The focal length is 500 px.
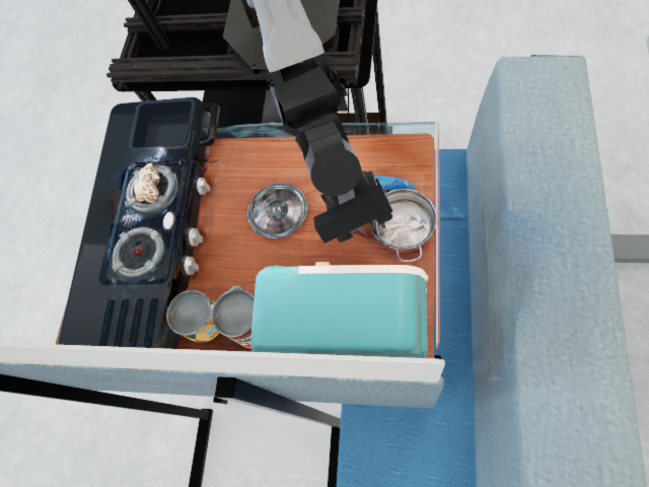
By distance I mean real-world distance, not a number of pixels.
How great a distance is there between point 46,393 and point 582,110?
881 millimetres

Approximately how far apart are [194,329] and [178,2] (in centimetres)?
69.5

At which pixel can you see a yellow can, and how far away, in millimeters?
[192, 316], 712 millimeters

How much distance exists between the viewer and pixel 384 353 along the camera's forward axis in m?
0.554

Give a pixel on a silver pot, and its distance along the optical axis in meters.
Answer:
(411, 222), 0.762 meters

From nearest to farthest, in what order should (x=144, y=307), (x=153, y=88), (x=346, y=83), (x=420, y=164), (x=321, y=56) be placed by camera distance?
1. (x=321, y=56)
2. (x=144, y=307)
3. (x=420, y=164)
4. (x=346, y=83)
5. (x=153, y=88)

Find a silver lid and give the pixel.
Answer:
[278, 209]

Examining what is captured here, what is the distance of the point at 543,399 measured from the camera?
0.571 meters

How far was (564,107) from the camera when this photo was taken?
672 mm

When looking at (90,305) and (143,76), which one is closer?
(90,305)

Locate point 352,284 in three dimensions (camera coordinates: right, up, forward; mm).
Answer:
(33, -48, 579)

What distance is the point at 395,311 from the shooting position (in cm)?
55.9

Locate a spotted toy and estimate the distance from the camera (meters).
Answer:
[148,193], 0.780 meters

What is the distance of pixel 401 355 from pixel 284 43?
0.368 m

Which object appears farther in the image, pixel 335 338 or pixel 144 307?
pixel 144 307

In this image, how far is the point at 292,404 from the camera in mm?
782

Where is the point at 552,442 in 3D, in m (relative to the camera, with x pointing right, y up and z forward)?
(0.253, -0.221, 0.550)

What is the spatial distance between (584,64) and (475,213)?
0.295m

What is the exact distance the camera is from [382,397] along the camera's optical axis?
2.106ft

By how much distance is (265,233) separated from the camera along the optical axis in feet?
2.601

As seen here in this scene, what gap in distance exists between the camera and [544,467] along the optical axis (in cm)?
54.8
